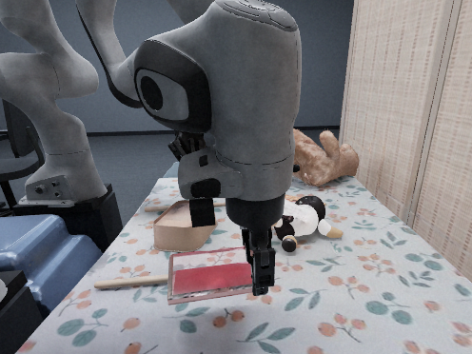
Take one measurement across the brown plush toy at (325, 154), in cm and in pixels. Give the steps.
True size ≈ 17.0 cm
Edges: (325, 182), (326, 131)
Size in pixels = √((326 − 325)² + (182 − 131)²) = 51 px
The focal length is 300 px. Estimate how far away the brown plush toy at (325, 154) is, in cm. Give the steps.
Distance = focal length × true size / size in pixels = 300 × 17.0 / 51 = 100.0 cm
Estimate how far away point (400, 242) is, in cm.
70.9
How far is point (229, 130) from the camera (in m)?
0.290
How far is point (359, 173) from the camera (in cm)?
126.2
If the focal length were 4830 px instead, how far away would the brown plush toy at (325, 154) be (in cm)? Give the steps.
Distance = focal length × true size / size in pixels = 4830 × 17.0 / 51 = 1610.0 cm
